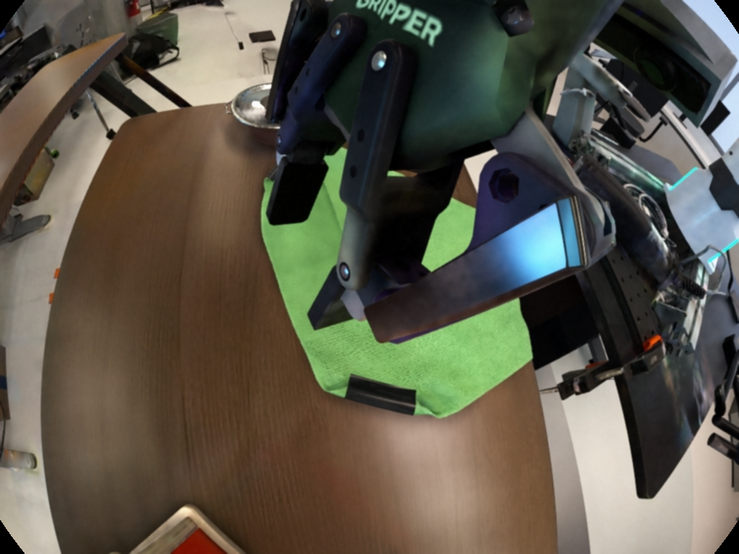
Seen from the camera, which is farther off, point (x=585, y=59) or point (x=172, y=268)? point (x=585, y=59)
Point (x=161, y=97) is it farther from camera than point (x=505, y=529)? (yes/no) yes
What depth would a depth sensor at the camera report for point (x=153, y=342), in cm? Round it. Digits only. 19
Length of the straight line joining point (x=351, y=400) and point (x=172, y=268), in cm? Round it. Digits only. 18
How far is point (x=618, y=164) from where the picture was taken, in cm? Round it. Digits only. 34
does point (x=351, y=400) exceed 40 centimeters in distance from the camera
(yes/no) no
